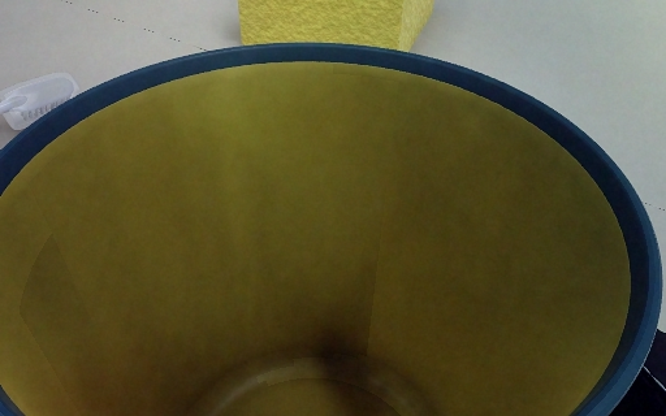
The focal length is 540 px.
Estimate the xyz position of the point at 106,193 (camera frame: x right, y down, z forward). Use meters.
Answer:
(-0.038, -0.002, 0.090)

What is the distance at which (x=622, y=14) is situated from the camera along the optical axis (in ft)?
1.27

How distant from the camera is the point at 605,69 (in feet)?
1.04

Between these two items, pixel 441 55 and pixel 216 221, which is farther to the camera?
pixel 441 55

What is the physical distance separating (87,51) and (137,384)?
0.883 ft

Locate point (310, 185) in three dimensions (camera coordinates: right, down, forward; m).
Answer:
(-0.005, -0.005, 0.117)

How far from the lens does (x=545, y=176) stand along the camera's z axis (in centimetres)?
8.3

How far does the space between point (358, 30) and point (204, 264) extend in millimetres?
218

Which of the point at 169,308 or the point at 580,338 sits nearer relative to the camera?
the point at 580,338

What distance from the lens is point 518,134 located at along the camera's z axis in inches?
3.42

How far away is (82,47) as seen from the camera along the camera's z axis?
1.069ft

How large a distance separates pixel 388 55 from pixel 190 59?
35 millimetres

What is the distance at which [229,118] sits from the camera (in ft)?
0.34

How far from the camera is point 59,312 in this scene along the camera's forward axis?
0.266ft

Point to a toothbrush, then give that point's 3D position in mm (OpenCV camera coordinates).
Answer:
(14, 102), at (-142, -47, 241)

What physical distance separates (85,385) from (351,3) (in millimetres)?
253

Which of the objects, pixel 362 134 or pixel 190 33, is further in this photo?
pixel 190 33

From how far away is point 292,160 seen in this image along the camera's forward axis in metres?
0.11
